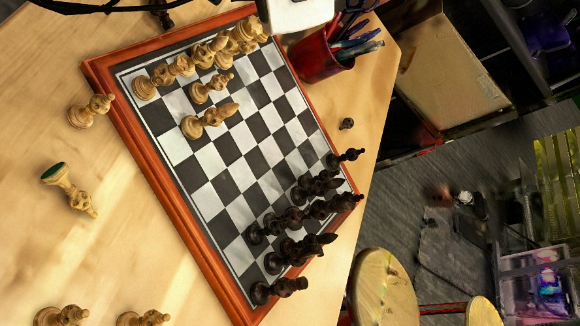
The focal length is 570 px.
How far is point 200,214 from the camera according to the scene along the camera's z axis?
0.690 meters

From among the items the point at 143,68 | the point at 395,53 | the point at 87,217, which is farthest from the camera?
the point at 395,53

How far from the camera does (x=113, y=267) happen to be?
0.602 m

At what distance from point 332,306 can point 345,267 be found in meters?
0.077

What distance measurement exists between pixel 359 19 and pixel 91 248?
0.832 metres

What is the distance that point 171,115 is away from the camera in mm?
703

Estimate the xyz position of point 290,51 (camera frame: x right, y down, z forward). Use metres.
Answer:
(0.002, -0.191, 0.977)

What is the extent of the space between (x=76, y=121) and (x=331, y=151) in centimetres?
45.3

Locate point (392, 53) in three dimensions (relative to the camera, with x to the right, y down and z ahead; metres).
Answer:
(0.235, -0.251, 1.309)

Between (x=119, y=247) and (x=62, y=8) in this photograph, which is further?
(x=119, y=247)

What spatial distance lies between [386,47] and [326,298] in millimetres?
659

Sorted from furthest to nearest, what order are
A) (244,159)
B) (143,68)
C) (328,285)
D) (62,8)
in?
(328,285), (244,159), (143,68), (62,8)

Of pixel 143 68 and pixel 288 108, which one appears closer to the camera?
pixel 143 68

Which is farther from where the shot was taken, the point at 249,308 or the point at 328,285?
the point at 328,285

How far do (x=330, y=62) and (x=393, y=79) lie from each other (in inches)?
14.64

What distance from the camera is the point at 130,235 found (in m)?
0.630

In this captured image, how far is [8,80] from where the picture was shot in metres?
0.576

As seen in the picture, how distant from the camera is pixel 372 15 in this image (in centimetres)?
128.7

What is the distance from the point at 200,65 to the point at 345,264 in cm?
39.2

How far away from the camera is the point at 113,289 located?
0.595 m

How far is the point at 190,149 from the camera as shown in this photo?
0.710 meters

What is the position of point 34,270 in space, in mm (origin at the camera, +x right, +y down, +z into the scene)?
(-240, 100, 539)

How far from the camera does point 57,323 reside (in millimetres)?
512
